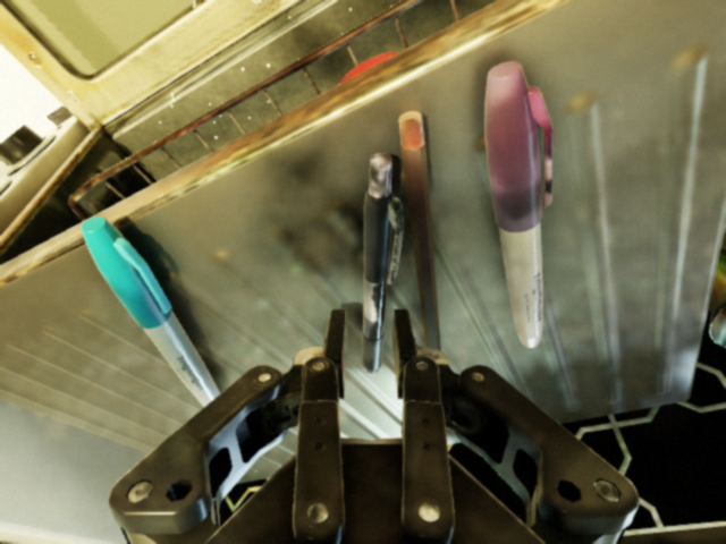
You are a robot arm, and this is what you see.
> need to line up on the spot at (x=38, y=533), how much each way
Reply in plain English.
Move 27.3 centimetres to the left and 23.7 centimetres down to align with the spot at (x=38, y=533).
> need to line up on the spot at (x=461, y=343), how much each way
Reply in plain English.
Move 5.2 centimetres to the right and 2.8 centimetres down to align with the spot at (x=461, y=343).
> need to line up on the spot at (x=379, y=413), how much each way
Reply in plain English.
Move 0.9 centimetres to the right and 11.3 centimetres down to align with the spot at (x=379, y=413).
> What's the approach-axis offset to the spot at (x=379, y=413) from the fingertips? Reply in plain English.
About 5.6 centimetres, forward only.
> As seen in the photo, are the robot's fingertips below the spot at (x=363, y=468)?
No.
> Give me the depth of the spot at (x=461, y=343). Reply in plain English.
The spot at (x=461, y=343) sits about 22.4 centimetres away.
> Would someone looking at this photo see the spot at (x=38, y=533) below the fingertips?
Yes.
